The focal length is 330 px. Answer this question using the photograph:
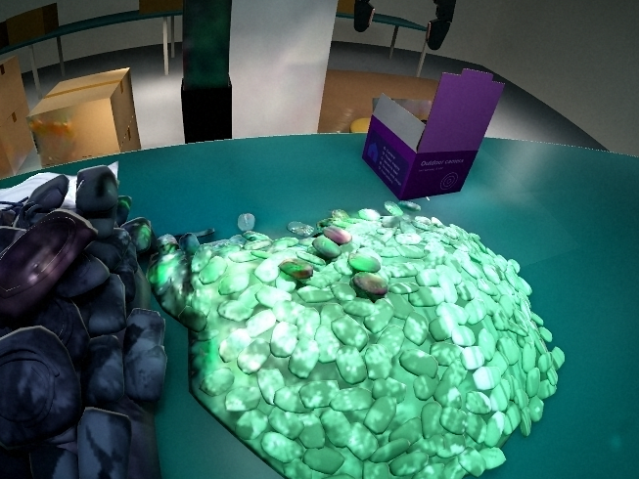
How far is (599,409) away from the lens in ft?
1.139

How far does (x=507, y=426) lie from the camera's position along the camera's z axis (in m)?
0.315

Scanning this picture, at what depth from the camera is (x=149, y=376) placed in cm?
30.0

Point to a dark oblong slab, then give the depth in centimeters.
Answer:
(4, 297), 19.1 centimeters

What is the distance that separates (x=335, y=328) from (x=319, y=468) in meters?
0.153

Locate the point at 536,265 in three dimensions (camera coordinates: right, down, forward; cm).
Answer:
(43.8, 5.3, 57.1)

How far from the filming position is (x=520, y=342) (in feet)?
1.262

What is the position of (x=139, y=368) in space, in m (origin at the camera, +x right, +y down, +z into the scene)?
(-0.195, 0.137, 0.304)

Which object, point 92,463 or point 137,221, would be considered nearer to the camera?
point 92,463

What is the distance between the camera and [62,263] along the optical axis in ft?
0.793

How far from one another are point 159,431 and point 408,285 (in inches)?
13.74

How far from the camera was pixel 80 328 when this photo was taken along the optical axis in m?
0.235

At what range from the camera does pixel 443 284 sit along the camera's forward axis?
39.8cm

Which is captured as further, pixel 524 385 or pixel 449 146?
pixel 449 146

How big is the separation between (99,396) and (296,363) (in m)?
0.204

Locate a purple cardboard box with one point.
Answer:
[390, 135]

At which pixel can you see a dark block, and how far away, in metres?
(93, 187), 0.327 metres

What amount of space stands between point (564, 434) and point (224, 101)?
103.3cm

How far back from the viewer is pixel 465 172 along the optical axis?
2.215ft
